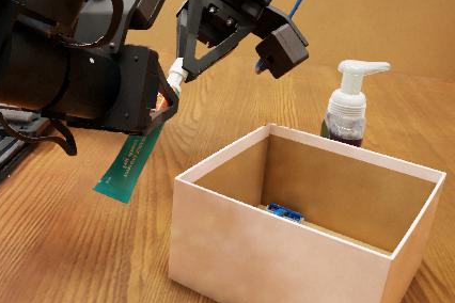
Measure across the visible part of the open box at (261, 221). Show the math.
Physical size ≈ 23.0 cm
Edge pixels: (173, 196), (419, 266)
Apparent size = √((419 - 173)² + (266 - 196)²) = 256 px
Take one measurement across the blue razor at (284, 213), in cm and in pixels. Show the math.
Physical size ≈ 3.8 cm
Edge pixels: (268, 207), (299, 219)
Apparent size = √((299 - 268)² + (219 - 207)²) = 33 px
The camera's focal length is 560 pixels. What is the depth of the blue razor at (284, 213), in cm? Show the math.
Distance from the camera = focal length × physical size / apparent size = 560 × 3.8 / 33 = 64.5 cm
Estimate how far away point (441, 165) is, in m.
0.80
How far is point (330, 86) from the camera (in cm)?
113.7
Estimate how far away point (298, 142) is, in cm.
60.0
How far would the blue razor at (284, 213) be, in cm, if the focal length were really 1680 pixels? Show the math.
Distance from the camera = focal length × physical size / apparent size = 1680 × 3.8 / 33 = 193.5 cm
